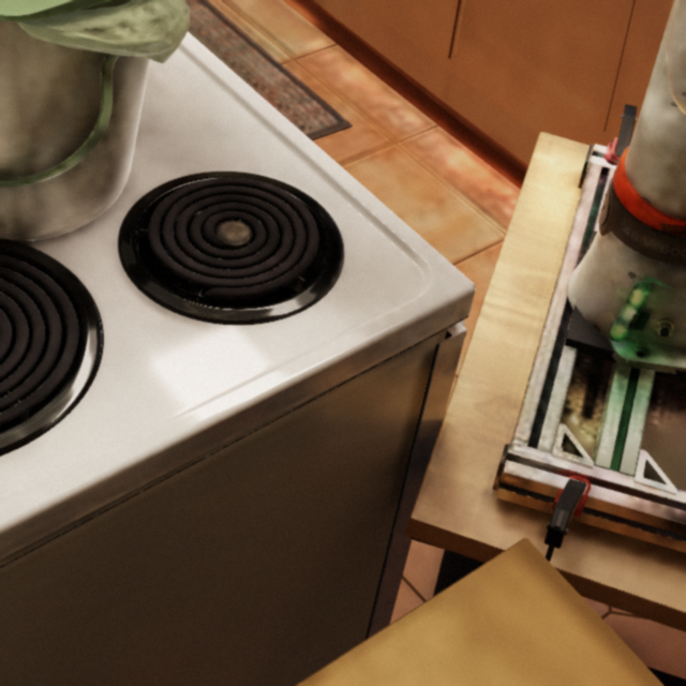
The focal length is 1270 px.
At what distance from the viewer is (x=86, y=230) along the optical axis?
42.34 inches

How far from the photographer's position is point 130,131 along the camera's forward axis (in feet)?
3.460

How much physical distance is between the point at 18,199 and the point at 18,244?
0.048 metres

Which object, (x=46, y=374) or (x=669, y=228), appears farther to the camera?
(x=669, y=228)

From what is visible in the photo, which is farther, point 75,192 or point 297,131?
point 297,131

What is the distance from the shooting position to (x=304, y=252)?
110.1 cm

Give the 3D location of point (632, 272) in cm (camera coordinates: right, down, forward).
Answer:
(26.8, -6.5, 117.6)

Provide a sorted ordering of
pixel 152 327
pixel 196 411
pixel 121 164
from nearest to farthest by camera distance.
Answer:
pixel 196 411 < pixel 152 327 < pixel 121 164

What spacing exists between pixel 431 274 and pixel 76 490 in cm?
36.2

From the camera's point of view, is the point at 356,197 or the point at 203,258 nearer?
the point at 203,258

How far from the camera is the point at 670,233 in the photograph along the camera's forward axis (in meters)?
1.132

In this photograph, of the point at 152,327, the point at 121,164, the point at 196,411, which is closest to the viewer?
the point at 196,411

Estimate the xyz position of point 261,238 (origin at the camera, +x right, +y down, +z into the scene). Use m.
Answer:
(-0.069, -0.088, 1.076)

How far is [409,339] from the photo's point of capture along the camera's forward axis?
1.054 meters

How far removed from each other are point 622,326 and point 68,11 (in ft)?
1.945

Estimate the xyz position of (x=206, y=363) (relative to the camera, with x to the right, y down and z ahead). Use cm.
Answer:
(-10.6, 1.6, 98.6)

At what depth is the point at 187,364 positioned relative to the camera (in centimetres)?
98.3

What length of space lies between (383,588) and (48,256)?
21.77 inches

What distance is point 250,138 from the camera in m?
1.188

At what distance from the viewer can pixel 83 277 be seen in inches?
40.82

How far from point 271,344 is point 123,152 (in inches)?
8.33

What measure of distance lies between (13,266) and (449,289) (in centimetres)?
35.9

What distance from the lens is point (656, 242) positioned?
1.148 m
